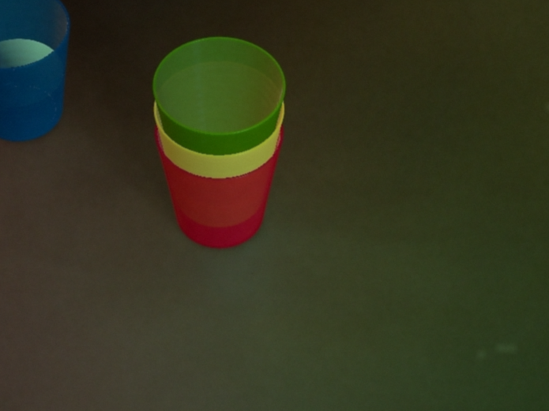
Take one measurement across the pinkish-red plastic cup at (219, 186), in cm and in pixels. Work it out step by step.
Actual size ≈ 6.3 cm
Edge pixels: (168, 186), (270, 186)
Apparent size = 270 - 168 = 102 px
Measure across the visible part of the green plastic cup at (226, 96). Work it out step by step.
Actual size ≈ 7.6 cm
Edge pixels: (154, 96), (284, 96)
Apparent size = 284 - 154 = 130 px
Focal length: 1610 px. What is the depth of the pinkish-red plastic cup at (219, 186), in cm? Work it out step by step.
Depth = focal length × actual size / apparent size = 1610 × 6.3 / 102 = 99.4 cm
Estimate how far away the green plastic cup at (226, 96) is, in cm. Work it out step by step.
Depth = focal length × actual size / apparent size = 1610 × 7.6 / 130 = 94.1 cm
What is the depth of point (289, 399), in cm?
94.9
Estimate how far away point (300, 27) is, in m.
1.15
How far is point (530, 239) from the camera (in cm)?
103.2
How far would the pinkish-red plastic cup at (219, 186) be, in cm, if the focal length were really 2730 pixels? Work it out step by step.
Depth = focal length × actual size / apparent size = 2730 × 6.3 / 102 = 168.6 cm
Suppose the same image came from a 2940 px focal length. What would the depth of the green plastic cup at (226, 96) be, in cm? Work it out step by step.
Depth = focal length × actual size / apparent size = 2940 × 7.6 / 130 = 171.9 cm
